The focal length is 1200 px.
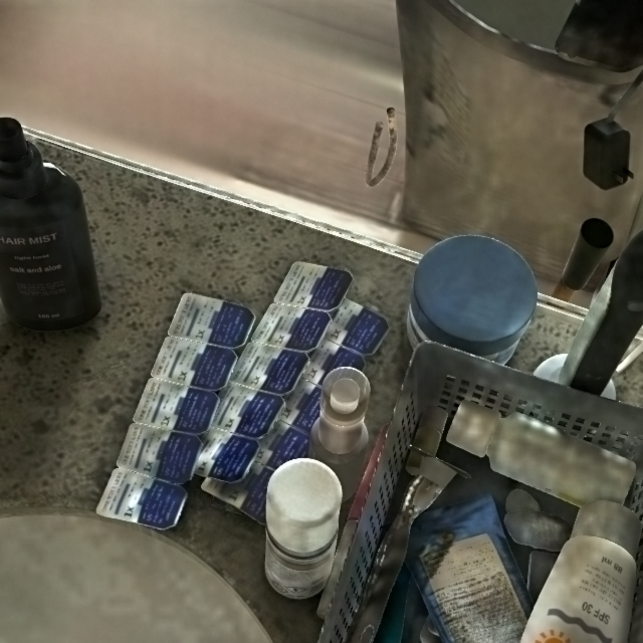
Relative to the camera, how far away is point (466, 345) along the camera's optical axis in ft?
2.184

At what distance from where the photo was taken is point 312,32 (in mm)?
1907

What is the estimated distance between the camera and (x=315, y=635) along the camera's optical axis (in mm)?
633

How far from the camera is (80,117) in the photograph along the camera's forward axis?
1.805 metres

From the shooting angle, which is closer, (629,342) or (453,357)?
(629,342)

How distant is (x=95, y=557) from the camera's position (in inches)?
27.35

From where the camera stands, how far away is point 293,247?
0.747m

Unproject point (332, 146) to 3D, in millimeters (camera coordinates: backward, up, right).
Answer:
(-1802, 264, 16)

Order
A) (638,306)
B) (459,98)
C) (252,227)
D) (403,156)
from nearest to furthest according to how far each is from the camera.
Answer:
(638,306) < (252,227) < (459,98) < (403,156)

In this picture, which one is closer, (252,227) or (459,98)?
(252,227)

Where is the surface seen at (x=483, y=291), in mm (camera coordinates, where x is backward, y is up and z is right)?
(-677, 17, 92)

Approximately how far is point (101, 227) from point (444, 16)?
0.640 m

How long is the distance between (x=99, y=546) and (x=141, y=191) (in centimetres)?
22.5

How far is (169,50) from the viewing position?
6.151 ft

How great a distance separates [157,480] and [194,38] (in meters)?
1.344

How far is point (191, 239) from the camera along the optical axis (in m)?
0.747

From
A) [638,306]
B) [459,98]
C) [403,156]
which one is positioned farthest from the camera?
[403,156]

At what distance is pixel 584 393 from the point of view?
0.641 m

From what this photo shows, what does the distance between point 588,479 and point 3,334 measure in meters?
0.347

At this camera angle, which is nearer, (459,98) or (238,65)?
(459,98)

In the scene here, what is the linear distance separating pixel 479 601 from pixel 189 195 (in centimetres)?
31.3

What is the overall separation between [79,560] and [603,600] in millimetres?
298

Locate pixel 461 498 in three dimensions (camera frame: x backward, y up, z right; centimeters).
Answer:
(-67.1, -9.9, 7.9)
